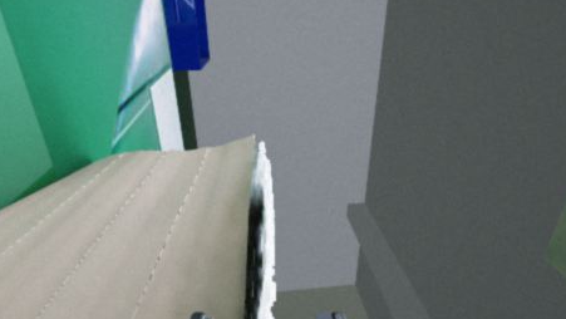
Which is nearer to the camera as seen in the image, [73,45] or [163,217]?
[163,217]

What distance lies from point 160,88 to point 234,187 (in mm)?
572

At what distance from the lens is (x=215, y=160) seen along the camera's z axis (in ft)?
1.12

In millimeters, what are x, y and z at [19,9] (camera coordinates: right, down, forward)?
(-272, -156, 279)

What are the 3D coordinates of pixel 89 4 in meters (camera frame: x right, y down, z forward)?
(-0.289, -0.233, 0.405)

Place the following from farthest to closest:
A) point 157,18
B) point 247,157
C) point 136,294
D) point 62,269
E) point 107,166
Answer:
point 157,18 > point 107,166 > point 247,157 > point 62,269 > point 136,294

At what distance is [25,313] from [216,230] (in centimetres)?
10.7

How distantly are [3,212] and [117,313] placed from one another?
0.618 feet

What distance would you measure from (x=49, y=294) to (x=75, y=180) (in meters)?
0.18

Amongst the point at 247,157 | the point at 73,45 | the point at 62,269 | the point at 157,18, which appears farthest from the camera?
the point at 157,18

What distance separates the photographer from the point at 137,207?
0.849 ft

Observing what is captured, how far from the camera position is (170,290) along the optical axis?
0.583ft

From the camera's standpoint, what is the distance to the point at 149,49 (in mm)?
662

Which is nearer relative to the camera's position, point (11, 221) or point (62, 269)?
point (62, 269)

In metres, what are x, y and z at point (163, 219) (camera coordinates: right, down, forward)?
(-0.094, 0.043, 0.241)

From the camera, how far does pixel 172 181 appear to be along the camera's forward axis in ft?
0.99

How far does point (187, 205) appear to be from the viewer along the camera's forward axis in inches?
10.16

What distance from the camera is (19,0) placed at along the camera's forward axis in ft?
0.91

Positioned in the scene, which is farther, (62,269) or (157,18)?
(157,18)

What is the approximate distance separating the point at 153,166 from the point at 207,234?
0.513 feet

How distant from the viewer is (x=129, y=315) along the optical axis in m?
0.16

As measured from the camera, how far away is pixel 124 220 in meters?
0.24

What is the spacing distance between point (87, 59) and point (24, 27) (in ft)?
0.39
